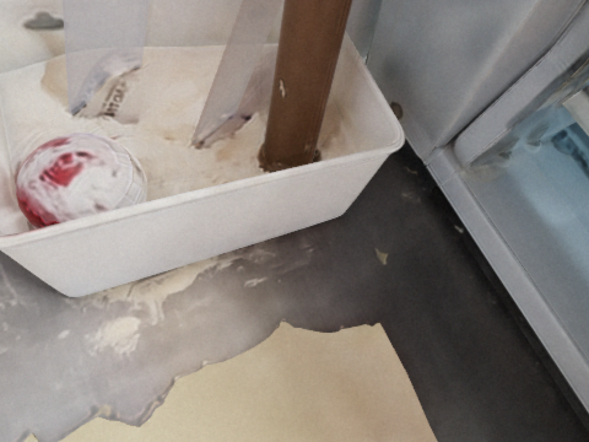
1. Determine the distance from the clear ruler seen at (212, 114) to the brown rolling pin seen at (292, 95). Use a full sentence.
Between the clear ruler seen at (212, 114) and the brown rolling pin seen at (292, 95), the distance is 4.5 cm.
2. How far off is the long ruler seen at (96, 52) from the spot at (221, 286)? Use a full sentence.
The long ruler seen at (96, 52) lies at a distance from the spot at (221, 286) of about 13.5 cm.
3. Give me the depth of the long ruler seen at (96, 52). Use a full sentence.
From the viewpoint of this photo, the long ruler seen at (96, 52) is 16.6 cm away.
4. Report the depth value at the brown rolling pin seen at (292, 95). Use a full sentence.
The camera sees the brown rolling pin seen at (292, 95) at a depth of 18.0 cm.
